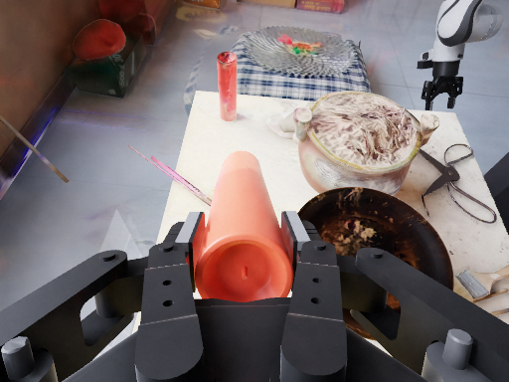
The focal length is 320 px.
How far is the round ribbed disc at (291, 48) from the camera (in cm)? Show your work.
Actual span ≈ 47.4 cm
Edge pixels: (244, 41), (354, 59)
Apparent span = sqrt((354 - 244)^2 + (59 - 41)^2) = 111 px
Depth = focal length * actual span / apparent span = 320 * 47.4 / 111 = 136.6 cm
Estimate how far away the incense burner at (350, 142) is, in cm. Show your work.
Actual span ≈ 18.3 cm
Edge pixels: (298, 141), (424, 144)
Apparent span = sqrt((424 - 298)^2 + (144 - 141)^2) = 126 px
Depth = focal length * actual span / apparent span = 320 * 18.3 / 126 = 46.5 cm
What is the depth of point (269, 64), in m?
1.265
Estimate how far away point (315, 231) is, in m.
0.141
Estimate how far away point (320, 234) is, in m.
0.399
